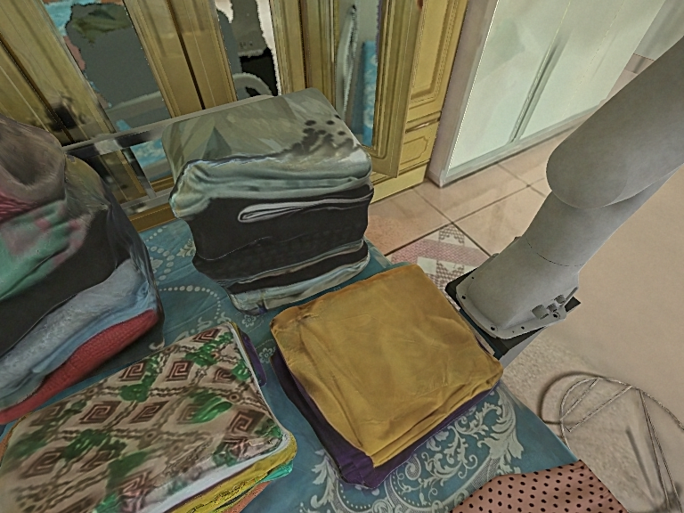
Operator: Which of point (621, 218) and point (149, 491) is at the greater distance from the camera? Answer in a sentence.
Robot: Point (621, 218) is the more distant one.
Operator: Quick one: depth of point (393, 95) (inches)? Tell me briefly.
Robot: Roughly 35 inches from the viewpoint.
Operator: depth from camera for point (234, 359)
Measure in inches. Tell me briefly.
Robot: Roughly 21 inches from the viewpoint.
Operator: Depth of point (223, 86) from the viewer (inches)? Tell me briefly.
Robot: About 34 inches from the camera.
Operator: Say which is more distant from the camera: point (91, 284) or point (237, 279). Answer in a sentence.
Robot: Point (237, 279) is further away.
